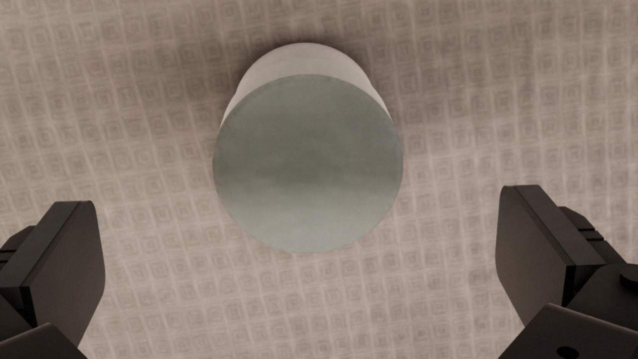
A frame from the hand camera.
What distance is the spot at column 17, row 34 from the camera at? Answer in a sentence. The spot at column 17, row 34 lies at roughly 22 cm from the camera.
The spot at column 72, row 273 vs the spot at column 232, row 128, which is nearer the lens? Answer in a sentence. Of the spot at column 72, row 273 and the spot at column 232, row 128, the lower depth value goes to the spot at column 72, row 273.
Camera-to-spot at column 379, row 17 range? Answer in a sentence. The spot at column 379, row 17 has a depth from the camera of 23 cm.
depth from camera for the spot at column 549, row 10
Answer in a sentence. The distance between the lens and the spot at column 549, row 10 is 23 cm.
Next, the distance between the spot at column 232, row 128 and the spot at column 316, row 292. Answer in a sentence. The distance of the spot at column 232, row 128 from the spot at column 316, row 292 is about 10 cm.
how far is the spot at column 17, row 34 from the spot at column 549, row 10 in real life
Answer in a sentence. The distance separating the spot at column 549, row 10 and the spot at column 17, row 34 is roughly 17 cm.
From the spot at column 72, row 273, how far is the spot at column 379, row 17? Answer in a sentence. The straight-line distance between the spot at column 72, row 273 and the spot at column 379, row 17 is 14 cm.
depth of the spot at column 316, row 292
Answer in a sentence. The distance from the camera to the spot at column 316, row 292 is 26 cm.
